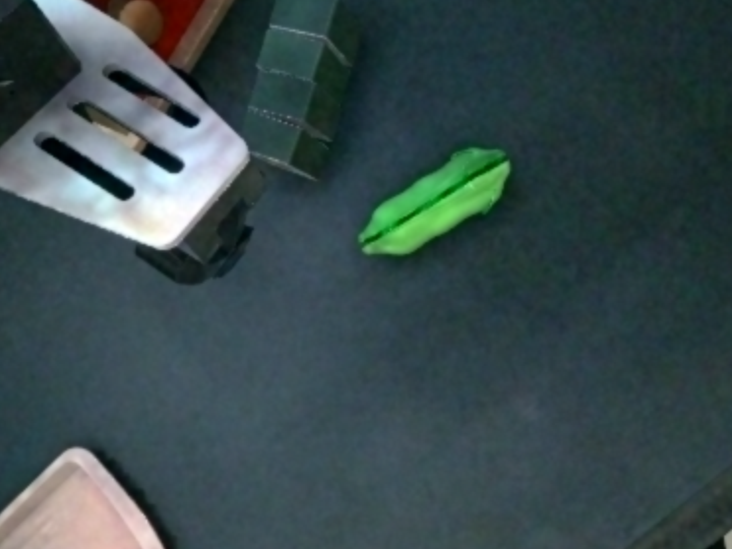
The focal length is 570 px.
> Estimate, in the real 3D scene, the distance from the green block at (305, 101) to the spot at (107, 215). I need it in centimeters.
16.8
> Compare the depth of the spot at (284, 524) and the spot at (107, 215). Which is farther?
spot at (284, 524)
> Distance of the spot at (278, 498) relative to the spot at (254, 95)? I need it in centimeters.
23.8
